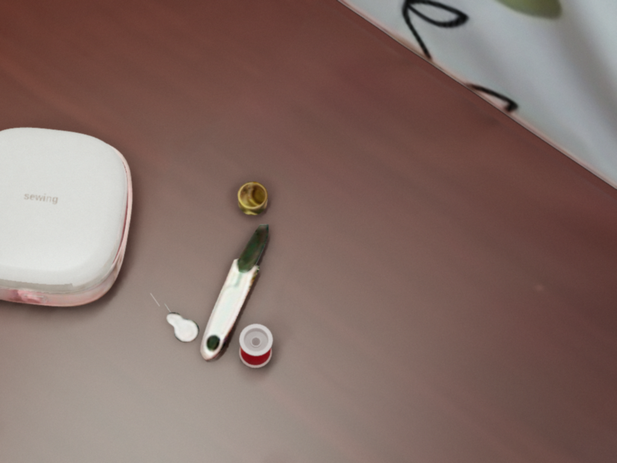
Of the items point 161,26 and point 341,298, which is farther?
point 161,26

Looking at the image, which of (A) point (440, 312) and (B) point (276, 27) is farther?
(B) point (276, 27)

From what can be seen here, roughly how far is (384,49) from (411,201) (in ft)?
0.41

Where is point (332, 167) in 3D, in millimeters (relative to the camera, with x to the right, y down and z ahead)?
(17, -47, 1173)

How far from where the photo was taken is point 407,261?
45.17 inches

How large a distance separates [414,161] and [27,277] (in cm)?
29.5

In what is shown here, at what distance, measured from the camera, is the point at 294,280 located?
1138mm

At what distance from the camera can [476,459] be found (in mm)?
1094

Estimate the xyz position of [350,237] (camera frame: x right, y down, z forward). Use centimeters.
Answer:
(3.0, 0.5, 115.2)

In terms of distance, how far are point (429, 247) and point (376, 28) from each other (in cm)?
18.1

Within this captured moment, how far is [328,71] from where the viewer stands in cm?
120.3

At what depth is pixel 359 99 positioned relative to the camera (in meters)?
1.20

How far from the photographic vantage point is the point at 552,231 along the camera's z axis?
116.2 cm

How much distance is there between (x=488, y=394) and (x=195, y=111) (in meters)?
0.30

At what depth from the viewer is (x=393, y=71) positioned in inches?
47.48

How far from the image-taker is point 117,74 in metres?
1.19
